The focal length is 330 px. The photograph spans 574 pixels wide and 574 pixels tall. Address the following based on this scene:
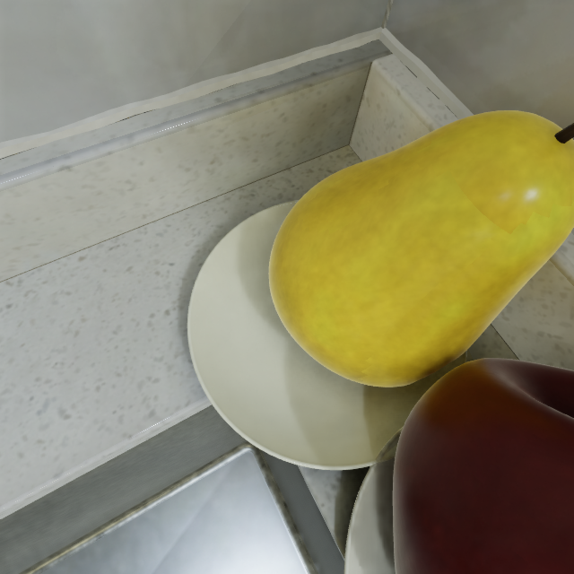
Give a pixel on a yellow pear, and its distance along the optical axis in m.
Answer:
[434, 202], 0.066 m

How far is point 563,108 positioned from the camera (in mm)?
98

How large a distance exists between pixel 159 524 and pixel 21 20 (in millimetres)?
335

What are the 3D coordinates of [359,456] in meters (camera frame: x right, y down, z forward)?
(0.023, 0.055, 0.106)

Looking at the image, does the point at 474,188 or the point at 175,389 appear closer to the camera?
the point at 474,188

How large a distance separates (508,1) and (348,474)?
0.160 meters

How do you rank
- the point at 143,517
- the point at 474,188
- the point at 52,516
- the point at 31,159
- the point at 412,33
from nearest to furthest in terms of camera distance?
the point at 474,188, the point at 31,159, the point at 412,33, the point at 52,516, the point at 143,517

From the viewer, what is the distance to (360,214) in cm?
7.8

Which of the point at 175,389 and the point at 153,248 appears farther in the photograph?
the point at 153,248

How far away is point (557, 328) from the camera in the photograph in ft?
0.377

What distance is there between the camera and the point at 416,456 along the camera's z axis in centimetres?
7.6

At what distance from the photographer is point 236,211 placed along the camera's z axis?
15.9cm

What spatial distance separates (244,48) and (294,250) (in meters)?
0.084

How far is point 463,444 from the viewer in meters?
0.066

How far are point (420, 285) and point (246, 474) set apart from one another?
28.8 centimetres

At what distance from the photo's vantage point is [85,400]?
0.123m

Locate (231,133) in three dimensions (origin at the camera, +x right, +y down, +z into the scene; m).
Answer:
(-0.022, -0.063, 0.134)

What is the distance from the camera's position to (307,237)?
0.090 meters
